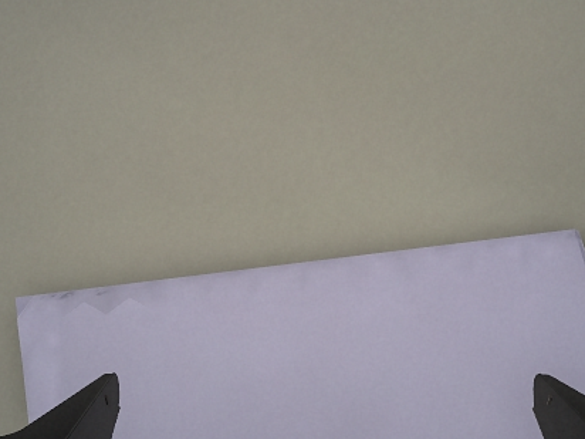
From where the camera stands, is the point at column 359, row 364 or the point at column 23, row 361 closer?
The nearer one is the point at column 359, row 364.
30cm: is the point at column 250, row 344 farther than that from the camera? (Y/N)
N
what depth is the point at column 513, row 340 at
Close to 19.8cm.
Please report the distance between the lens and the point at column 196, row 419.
Its depth is about 21.8cm.
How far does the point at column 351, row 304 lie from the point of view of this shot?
Maybe 21.2cm.
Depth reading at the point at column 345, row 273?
The point at column 345, row 273 sits about 21.8cm away.
